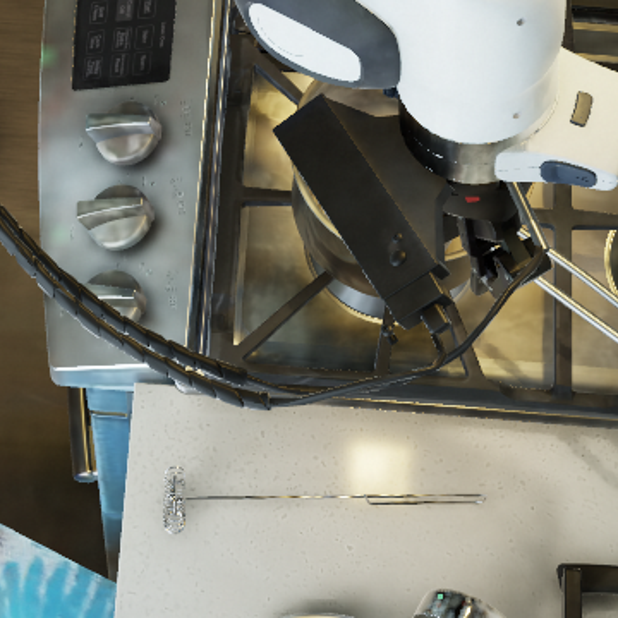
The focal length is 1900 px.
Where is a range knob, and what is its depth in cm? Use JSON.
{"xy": [102, 218], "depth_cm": 141.3}
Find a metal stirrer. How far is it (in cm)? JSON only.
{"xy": [172, 496], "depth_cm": 133.9}
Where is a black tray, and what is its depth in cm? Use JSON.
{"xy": [606, 575], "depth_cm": 133.8}
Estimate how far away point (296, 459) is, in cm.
138.8
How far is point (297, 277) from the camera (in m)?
1.47
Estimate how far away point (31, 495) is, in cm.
230.0
